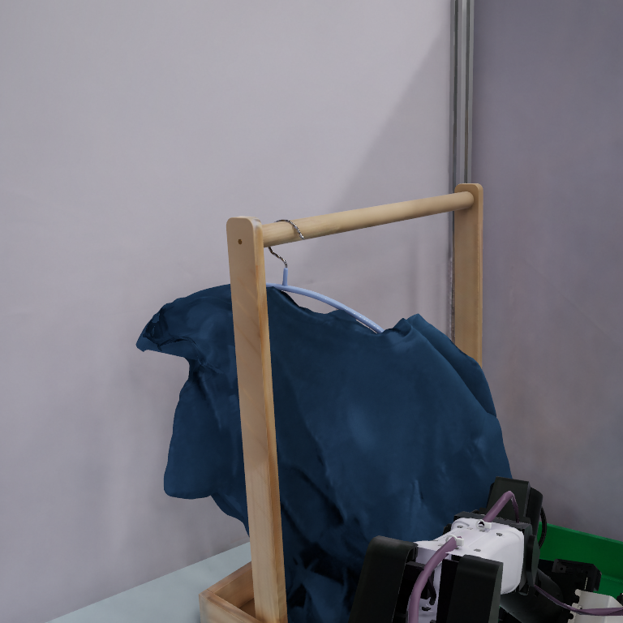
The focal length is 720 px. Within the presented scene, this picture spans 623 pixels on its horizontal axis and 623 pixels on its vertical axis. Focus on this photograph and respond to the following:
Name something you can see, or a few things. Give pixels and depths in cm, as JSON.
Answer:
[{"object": "wooden clothes rack", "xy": [247, 239], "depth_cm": 83.1}, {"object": "light blue hanger", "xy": [337, 305], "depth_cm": 88.6}]

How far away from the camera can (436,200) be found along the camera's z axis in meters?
1.121

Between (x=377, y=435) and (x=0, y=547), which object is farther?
(x=0, y=547)

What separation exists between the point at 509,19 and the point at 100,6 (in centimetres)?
67.9

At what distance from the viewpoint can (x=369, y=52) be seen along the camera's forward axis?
119.8 cm

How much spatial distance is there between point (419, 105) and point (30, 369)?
78.6 centimetres

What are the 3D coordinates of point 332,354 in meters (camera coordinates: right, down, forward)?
(0.027, 0.054, 0.900)

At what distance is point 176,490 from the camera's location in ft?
3.381

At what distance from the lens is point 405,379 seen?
33.72 inches

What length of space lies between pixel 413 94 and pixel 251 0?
0.347m

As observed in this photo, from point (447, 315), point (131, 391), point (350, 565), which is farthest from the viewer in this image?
point (447, 315)

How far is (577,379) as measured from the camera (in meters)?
1.226

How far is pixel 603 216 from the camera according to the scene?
1.135 meters

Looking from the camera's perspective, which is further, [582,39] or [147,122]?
[582,39]

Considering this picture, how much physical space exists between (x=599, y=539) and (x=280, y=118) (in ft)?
2.661

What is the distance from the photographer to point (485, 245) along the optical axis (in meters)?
1.348

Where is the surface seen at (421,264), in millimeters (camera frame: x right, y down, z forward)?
(206, -89, 1353)

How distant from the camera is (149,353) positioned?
107.1 centimetres
